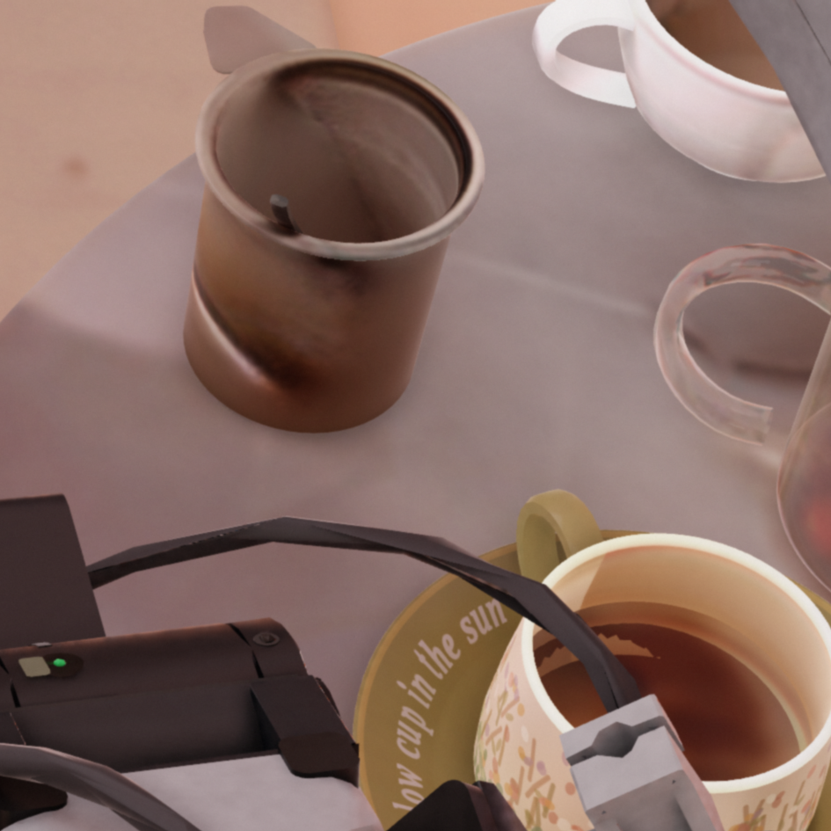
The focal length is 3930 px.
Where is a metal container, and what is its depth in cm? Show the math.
Pixel: (298, 185)
Edges: (317, 433), (348, 50)
Apparent size = √((348 - 317)² + (433 - 50)²) = 384 px
Physical size ≈ 11.3 cm
Depth = focal length · physical size / apparent size = 3930 · 11.3 / 384 = 115.6 cm
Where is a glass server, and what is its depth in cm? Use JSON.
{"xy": [821, 473], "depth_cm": 113.4}
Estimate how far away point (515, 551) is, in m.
1.122
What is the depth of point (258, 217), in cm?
110.6
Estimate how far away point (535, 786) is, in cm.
104.0
